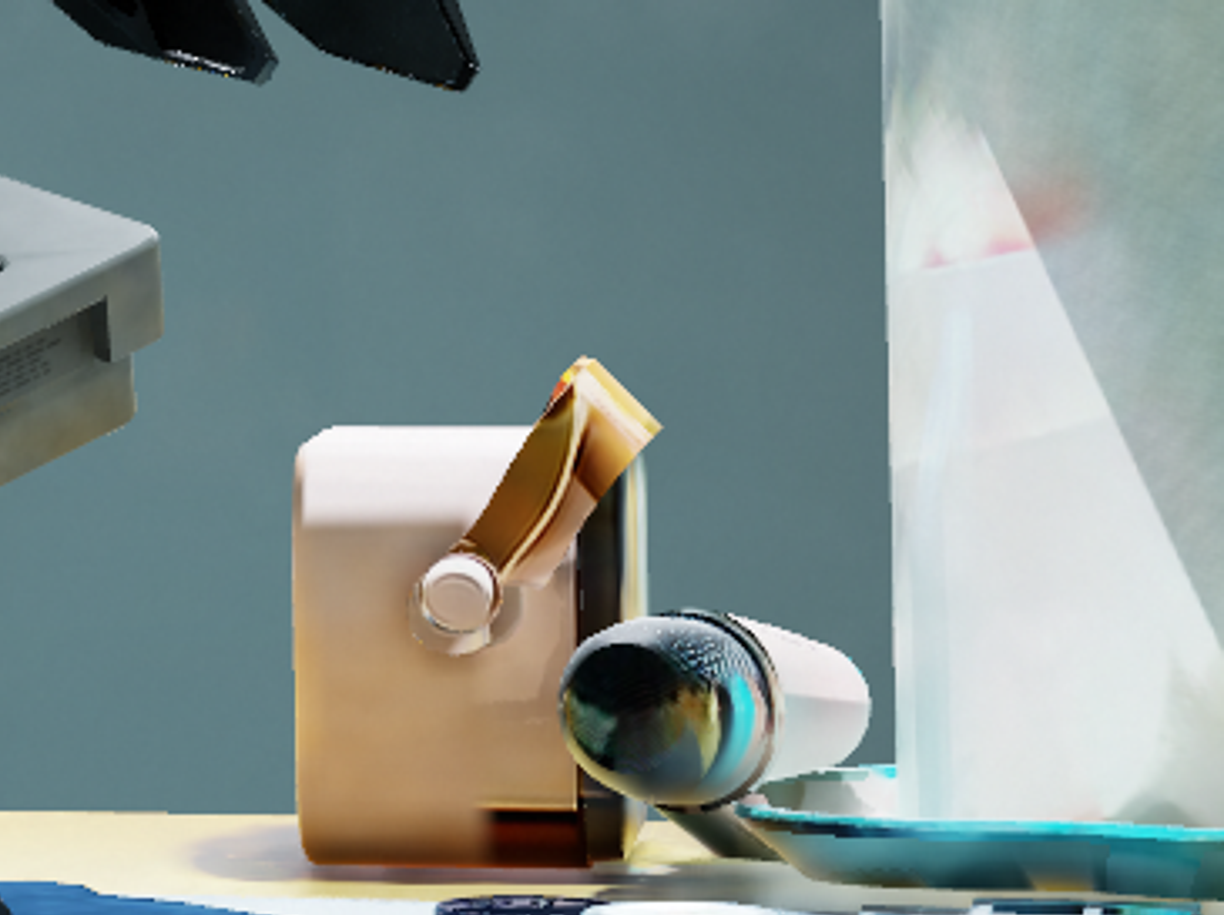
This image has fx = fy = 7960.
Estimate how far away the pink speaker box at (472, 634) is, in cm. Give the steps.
Real span ≈ 8.6 cm
Opposite edges: (469, 867), (476, 429)
Span in the image = √((476 − 469)² + (867 − 429)²) = 438 px
Distance from the camera = focal length × real span ÷ span in the image = 7960 × 8.6 ÷ 438 = 156.3 cm
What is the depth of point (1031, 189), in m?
1.497
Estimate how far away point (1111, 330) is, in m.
1.489
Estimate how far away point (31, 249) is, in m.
1.116
